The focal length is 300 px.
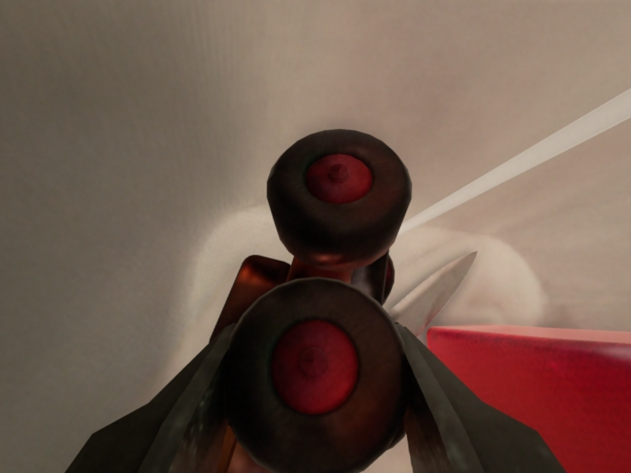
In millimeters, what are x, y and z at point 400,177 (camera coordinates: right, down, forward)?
(22, -15, 77)

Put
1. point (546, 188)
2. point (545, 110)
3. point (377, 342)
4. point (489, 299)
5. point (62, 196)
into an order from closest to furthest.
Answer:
point (377, 342)
point (62, 196)
point (545, 110)
point (546, 188)
point (489, 299)

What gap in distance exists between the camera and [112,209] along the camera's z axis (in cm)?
9.7

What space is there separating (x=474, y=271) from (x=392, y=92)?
0.146 metres

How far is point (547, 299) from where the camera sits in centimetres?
20.7

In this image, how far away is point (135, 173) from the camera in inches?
3.86

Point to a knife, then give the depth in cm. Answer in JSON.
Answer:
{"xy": [413, 306], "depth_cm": 17.8}

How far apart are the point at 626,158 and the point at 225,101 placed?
0.171 meters

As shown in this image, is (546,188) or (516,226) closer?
(546,188)

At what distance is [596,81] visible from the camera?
96 millimetres

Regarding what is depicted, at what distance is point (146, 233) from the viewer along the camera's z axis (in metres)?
0.115

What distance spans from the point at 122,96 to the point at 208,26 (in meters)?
0.029

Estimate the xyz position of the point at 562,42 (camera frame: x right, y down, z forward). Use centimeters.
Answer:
(7.0, -5.5, 8.5)

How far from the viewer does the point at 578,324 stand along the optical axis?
19.1 centimetres

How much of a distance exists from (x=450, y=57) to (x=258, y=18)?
0.187ft

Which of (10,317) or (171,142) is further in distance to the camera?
(171,142)

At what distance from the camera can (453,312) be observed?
188 mm

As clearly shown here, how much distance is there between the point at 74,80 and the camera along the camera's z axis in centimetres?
7.0
